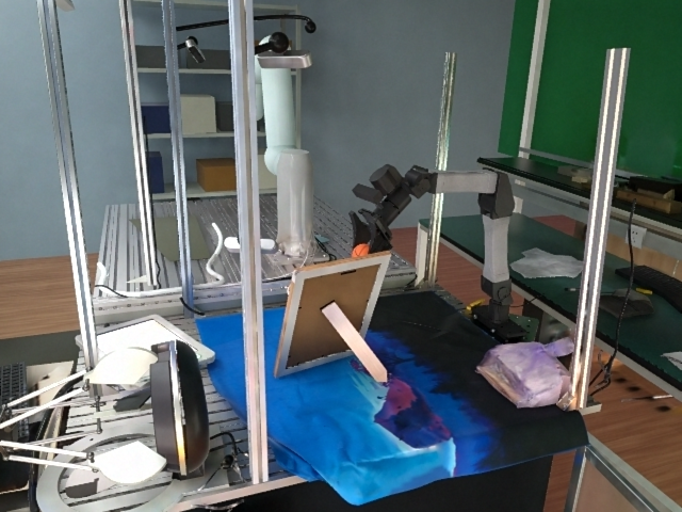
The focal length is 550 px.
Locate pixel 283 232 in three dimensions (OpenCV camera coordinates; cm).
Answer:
(-20.8, -8.7, 199.7)

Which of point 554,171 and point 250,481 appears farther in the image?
point 554,171

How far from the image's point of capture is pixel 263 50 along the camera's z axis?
2.711ft

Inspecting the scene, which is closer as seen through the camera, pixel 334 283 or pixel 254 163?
pixel 254 163

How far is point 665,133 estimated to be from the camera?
86.01 inches

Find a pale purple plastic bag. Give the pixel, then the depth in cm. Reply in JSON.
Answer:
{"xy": [537, 367], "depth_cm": 136.7}

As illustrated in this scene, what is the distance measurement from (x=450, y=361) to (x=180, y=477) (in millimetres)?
770

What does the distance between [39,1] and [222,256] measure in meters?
1.134

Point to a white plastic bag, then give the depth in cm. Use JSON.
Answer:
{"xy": [537, 264], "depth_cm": 227.8}

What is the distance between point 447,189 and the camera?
1444 millimetres

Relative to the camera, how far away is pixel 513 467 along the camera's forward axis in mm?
1384

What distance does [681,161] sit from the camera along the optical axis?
212.0 centimetres

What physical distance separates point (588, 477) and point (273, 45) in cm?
118.6

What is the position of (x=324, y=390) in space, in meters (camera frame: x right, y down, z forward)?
(-0.041, 0.331, 1.346)

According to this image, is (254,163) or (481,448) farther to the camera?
(481,448)

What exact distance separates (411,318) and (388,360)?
28.0 centimetres

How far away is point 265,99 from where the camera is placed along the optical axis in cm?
200.2

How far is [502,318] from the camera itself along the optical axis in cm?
163.9

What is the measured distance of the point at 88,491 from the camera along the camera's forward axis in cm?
101.4
